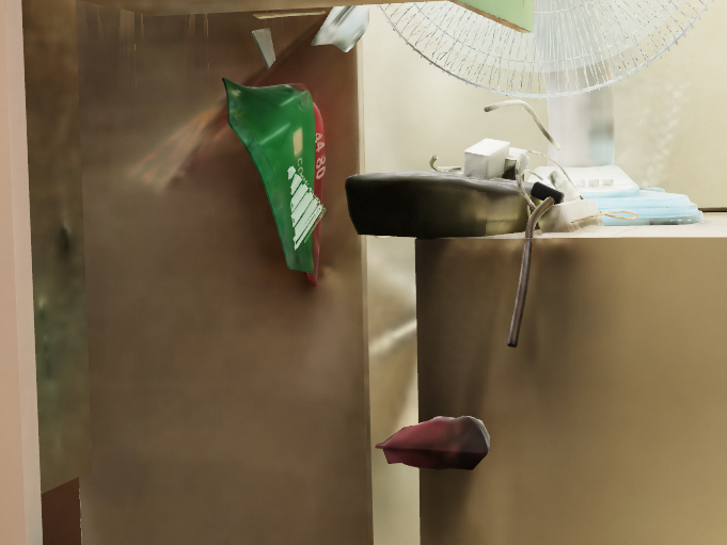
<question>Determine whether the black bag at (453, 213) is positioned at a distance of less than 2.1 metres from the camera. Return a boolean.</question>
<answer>true</answer>
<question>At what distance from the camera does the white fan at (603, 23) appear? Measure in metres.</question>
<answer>1.72 metres</answer>
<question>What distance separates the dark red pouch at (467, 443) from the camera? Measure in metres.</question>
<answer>1.39 metres</answer>
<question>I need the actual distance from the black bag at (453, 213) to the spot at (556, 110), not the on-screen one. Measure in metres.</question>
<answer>0.45 metres</answer>
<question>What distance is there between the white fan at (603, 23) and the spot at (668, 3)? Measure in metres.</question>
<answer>0.08 metres</answer>
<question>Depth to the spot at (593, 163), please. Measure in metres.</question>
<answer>1.85 metres</answer>
